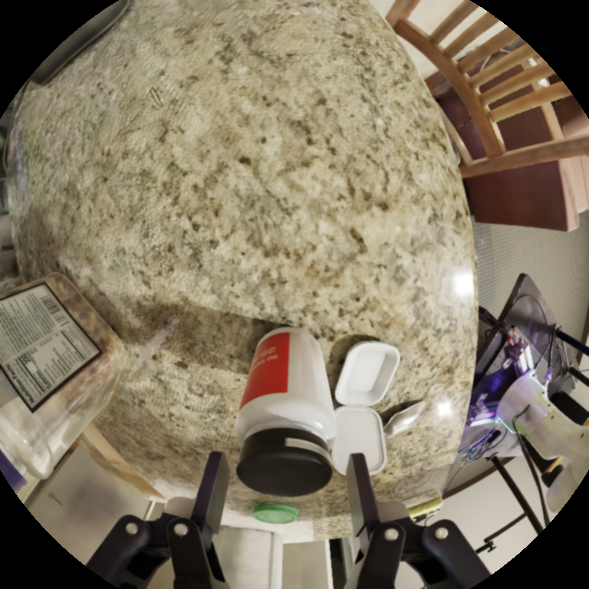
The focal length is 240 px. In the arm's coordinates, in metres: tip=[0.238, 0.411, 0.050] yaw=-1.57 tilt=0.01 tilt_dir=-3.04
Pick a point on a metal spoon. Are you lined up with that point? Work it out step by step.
Metal spoon: pixel (399, 418)
Where the gripper would land: (290, 368)
Gap right in the image ≈ 0.102 m
Gap up in the image ≈ -0.060 m
Image right, in the arm's axes = (cos(yaw), sin(yaw)) = (cos(-1.57), sin(-1.57)) = (0.001, -1.000)
Image up, in the arm's axes = (-sin(yaw), cos(yaw)) = (1.000, 0.001)
Move = gap right · image right + gap up · image up = 0.102 · (0.001, -1.000) + (-0.060) · (1.000, 0.001) = (-0.060, -0.102) m
Target = tip + move = (0.238, 0.411) + (-0.060, -0.102) = (0.178, 0.309) m
Distance to move = √((-0.060)² + (-0.102)²) = 0.118 m
Lined up (within 0.02 m)? 0.118 ≥ 0.02, so no
